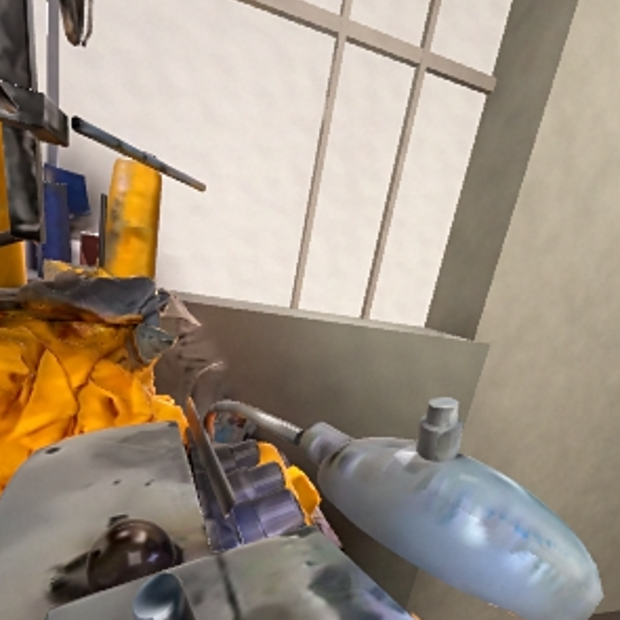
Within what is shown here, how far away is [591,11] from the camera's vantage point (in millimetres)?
981

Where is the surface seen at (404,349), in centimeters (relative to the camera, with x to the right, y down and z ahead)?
(20.6, 13.2, 91.7)

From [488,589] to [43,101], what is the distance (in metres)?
0.277

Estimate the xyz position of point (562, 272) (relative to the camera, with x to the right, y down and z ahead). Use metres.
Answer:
(0.593, -0.038, 1.049)

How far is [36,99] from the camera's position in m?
0.218

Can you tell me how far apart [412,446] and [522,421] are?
1153mm

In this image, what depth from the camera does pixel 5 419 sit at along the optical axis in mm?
311

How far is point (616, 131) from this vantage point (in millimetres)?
1046

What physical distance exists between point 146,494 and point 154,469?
22 mm

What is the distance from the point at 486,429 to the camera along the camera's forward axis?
40.76 inches

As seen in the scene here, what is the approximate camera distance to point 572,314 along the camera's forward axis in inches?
42.52

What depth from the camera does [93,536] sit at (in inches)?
4.98

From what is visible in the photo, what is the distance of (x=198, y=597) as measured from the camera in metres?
0.077

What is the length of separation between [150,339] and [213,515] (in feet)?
0.961

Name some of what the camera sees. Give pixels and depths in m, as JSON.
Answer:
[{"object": "grey gooseneck lamp", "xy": [473, 524], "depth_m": 0.080}]
